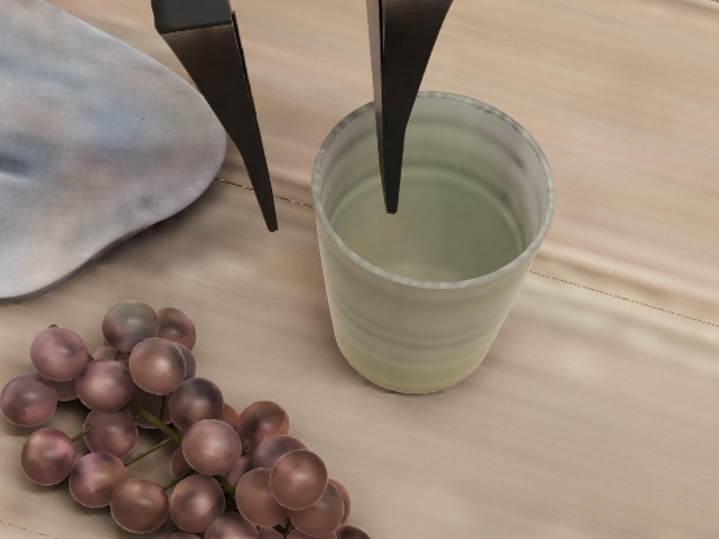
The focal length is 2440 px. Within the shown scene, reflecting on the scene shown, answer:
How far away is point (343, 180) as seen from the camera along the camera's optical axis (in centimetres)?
79.4

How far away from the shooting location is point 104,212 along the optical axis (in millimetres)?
836

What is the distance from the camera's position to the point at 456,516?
0.794m

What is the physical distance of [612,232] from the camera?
2.828ft

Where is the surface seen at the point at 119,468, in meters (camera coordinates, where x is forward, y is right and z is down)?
(0.776, -0.076, 0.063)

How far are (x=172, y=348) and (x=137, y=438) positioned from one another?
4.9 cm

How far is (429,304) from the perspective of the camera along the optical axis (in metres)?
0.753

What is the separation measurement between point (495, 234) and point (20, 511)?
0.181 m

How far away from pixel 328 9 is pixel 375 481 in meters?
0.201

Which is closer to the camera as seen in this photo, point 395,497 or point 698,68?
point 395,497

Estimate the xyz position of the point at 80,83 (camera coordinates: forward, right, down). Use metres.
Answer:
(0.877, -0.101, -0.067)

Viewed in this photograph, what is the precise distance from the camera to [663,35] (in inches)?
36.01

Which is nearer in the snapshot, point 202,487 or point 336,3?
point 202,487

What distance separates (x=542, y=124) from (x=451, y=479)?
0.153m

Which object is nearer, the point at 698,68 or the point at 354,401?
the point at 354,401

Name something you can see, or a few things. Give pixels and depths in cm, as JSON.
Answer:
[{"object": "dark red grapes", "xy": [121, 391], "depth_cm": 78.1}, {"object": "light green cup", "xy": [486, 227], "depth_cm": 81.7}]

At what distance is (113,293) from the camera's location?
833 millimetres

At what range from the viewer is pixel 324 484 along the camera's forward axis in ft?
2.417
